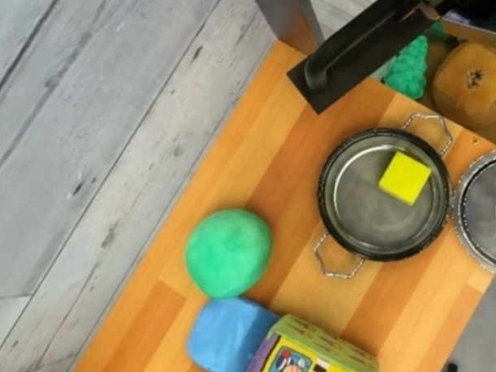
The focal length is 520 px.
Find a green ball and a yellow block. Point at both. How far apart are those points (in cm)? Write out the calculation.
Green ball: at (236, 238), depth: about 37.4 cm
Yellow block: at (396, 177), depth: about 38.8 cm
Offset in the image plane: about 12.4 cm
Depth offset = 38.8 - 37.4 = 1.4 cm
Distance = sqrt(offset in the image plane^2 + depth offset^2) = sqrt(12.4^2 + 1.4^2) = 12.5 cm
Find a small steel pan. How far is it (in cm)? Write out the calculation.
Location: (355, 175)
Opposite edges: (361, 131), (405, 259)
Apparent size = sqrt((405 - 361)^2 + (259 - 131)^2) = 135 px
Actual size: about 10.0 cm
Depth = focal length * actual size / apparent size = 520 * 10.0 / 135 = 38.5 cm
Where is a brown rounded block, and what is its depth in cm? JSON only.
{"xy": [488, 73], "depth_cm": 45.6}
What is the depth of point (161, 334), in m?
0.43
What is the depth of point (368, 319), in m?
0.41
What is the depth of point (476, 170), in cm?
41.1
